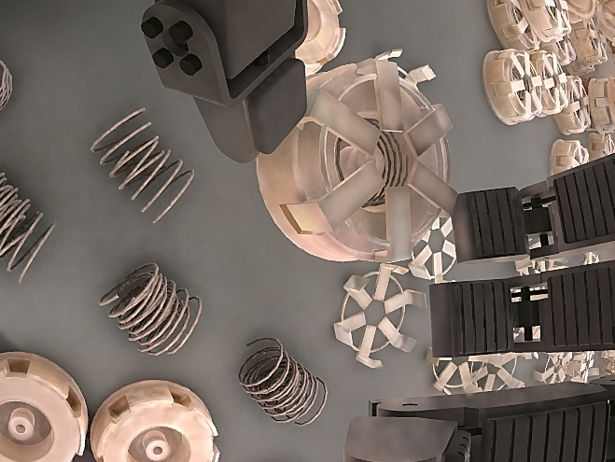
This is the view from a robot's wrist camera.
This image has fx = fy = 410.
At what distance from the camera does the surface at column 234, row 85 appear? [inches] Reply in plain English. Roughly 3.1 inches from the viewpoint.
Of the two, the surface at column 576, row 315 and the surface at column 472, row 252, which is closest to the camera? Reply in plain English. The surface at column 576, row 315 is in front.
How far off is the surface at column 471, row 338 from whoever took this picture? [inches] Reply in plain English. Somewhere near 4.3 inches.
